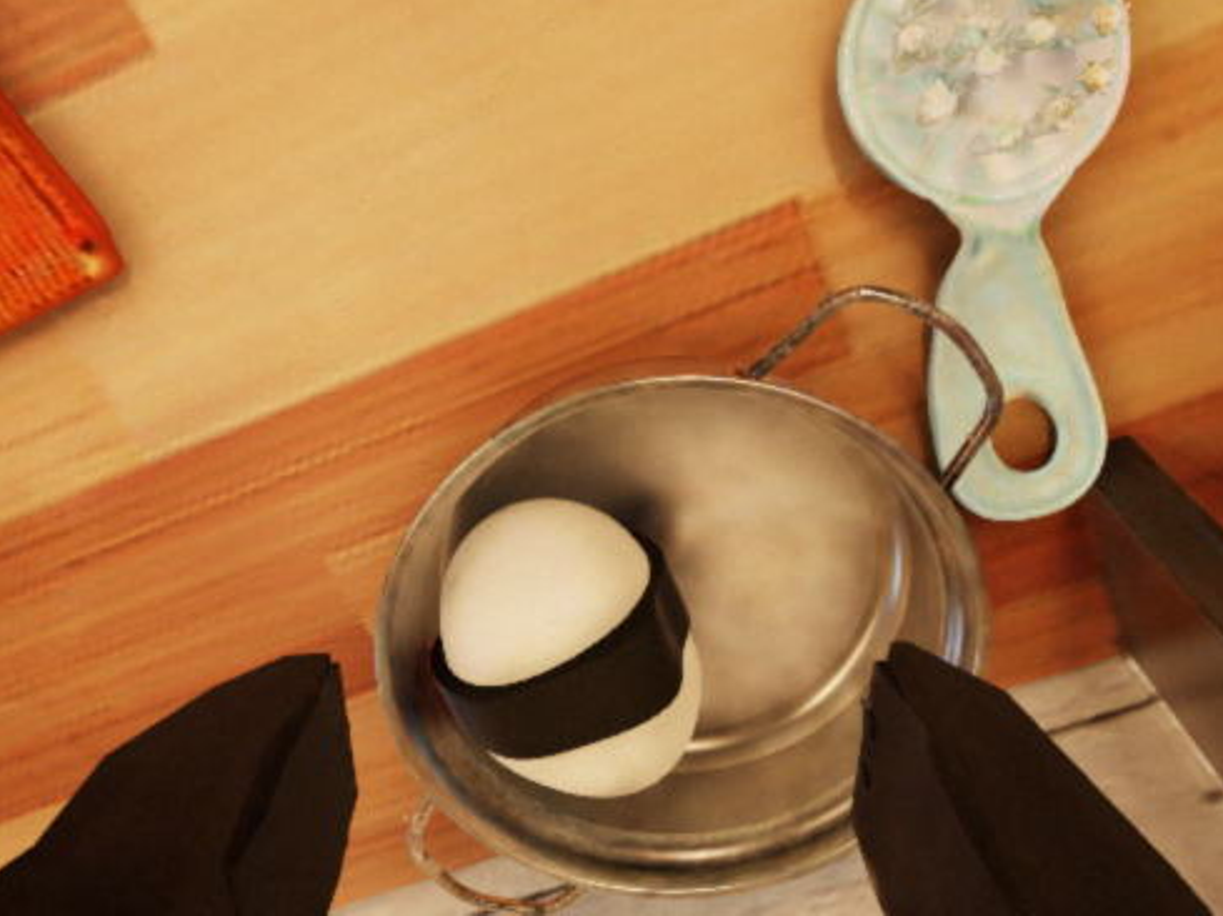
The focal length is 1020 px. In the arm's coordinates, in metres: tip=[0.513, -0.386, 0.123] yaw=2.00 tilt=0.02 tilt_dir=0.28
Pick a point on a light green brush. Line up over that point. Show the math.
Light green brush: pixel (981, 86)
Going straight down, the gripper lands at: (614, 447)
Gap right in the image ~ 0.053 m
Gap up in the image ~ 0.061 m
Image right, in the arm's axes = (cos(yaw), sin(yaw)) = (cos(2.00), sin(2.00)) = (-0.416, 0.909)
Image up, in the arm's axes = (-sin(yaw), cos(yaw)) = (-0.909, -0.416)
Move = gap right * image right + gap up * image up = 0.053 * (-0.416, 0.909) + 0.061 * (-0.909, -0.416) = (-0.077, 0.023) m
Goal = tip + move = (0.513, -0.386) + (-0.077, 0.023) = (0.436, -0.363) m
Distance to move = sqrt((-0.077)**2 + 0.023**2) = 0.080 m
Lined up to begin with (within 0.02 m)? 0.080 >= 0.02, so no
